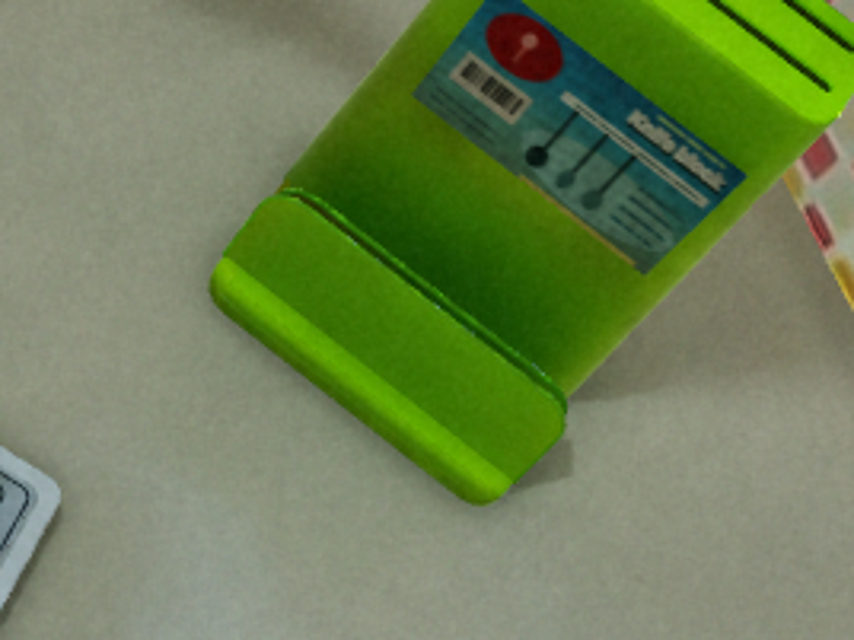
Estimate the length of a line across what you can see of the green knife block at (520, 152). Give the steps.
Physical size ≈ 12.5 cm
Edges: (392, 46), (676, 283)
Size in the image = √((676 − 392)² + (283 − 46)²) = 370 px
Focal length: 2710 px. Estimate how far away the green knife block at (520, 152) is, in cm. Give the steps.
Distance = focal length × physical size / size in the image = 2710 × 12.5 / 370 = 91.6 cm
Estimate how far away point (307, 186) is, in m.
0.99
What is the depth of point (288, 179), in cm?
99.9
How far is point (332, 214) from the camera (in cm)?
94.5
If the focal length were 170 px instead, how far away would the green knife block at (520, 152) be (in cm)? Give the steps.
Distance = focal length × physical size / size in the image = 170 × 12.5 / 370 = 5.7 cm
